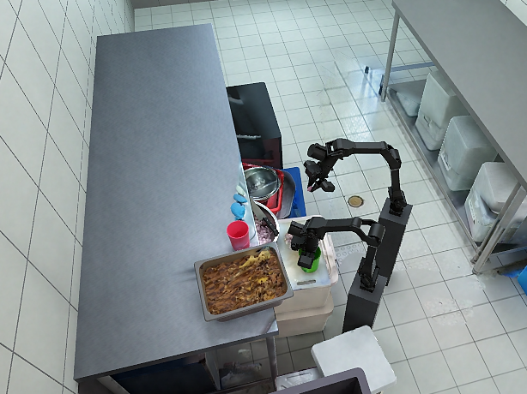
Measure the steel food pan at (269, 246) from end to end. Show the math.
True size ≈ 32.3 cm
Opposite edges: (200, 294), (286, 271)
Size in the image = √((286 - 200)² + (294 - 271)²) = 89 px
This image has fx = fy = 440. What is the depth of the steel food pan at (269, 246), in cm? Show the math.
Depth = focal length × true size / size in the image = 440 × 32.3 / 89 = 159.7 cm
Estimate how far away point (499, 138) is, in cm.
226.9
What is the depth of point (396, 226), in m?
2.200
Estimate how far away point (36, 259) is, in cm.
140.1
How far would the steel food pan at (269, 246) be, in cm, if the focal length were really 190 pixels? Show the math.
Depth = focal length × true size / size in the image = 190 × 32.3 / 89 = 69.0 cm
